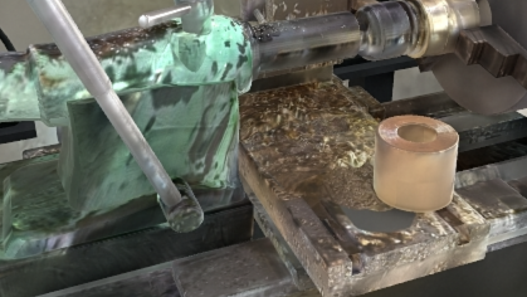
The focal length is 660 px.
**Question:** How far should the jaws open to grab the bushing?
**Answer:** 53 millimetres

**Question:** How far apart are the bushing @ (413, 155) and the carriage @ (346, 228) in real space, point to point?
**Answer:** 63 millimetres

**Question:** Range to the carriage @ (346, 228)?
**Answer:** 425 millimetres

